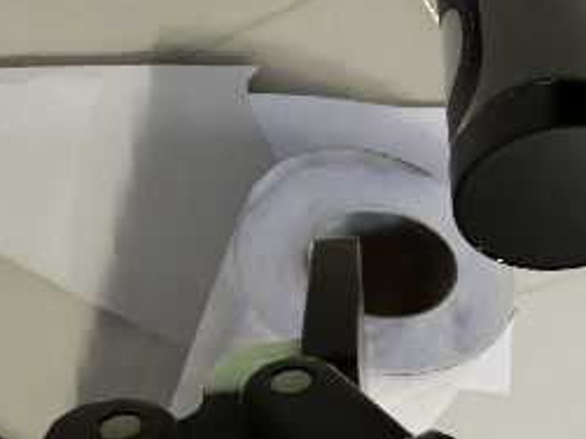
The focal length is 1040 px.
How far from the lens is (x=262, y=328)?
27.4 centimetres

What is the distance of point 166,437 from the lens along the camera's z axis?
112mm

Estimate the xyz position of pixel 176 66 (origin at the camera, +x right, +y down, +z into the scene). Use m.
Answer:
(-0.033, -0.043, 0.295)

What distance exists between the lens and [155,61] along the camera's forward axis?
11.80 inches

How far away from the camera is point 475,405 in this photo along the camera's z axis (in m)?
0.436

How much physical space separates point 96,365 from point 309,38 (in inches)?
7.38

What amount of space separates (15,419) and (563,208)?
0.313 meters

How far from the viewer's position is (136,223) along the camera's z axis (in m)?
0.349

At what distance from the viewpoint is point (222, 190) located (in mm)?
335

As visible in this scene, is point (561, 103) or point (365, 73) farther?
point (365, 73)

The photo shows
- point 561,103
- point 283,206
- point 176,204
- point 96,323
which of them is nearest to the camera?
point 561,103

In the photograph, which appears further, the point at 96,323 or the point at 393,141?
the point at 96,323

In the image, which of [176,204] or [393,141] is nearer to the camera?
[393,141]

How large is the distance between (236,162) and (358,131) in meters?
0.040

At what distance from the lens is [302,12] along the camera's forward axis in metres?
0.283

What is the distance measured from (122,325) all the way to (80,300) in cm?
2.0

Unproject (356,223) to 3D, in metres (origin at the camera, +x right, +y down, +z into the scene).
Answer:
(0.019, 0.001, 0.311)

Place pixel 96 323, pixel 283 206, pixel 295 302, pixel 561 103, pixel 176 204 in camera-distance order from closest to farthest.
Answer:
pixel 561 103, pixel 295 302, pixel 283 206, pixel 176 204, pixel 96 323

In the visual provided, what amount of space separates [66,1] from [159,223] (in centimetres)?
8.9

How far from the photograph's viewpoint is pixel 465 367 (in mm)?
285

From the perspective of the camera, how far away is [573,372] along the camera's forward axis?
41.5 centimetres

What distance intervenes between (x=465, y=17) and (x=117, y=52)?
115 mm

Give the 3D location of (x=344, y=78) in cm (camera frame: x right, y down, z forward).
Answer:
(1.5, -4.1, 30.0)
